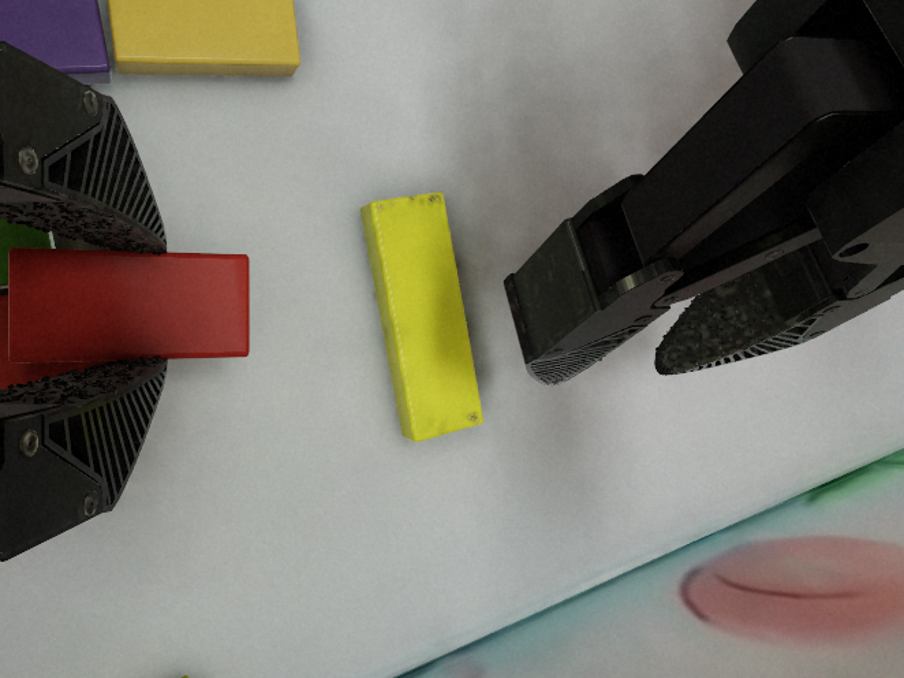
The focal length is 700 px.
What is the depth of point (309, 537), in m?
0.261
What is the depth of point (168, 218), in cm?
24.3
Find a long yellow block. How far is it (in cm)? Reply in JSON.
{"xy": [414, 226], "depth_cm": 26.2}
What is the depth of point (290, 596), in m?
0.258
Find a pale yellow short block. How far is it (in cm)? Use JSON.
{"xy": [178, 30], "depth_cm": 23.0}
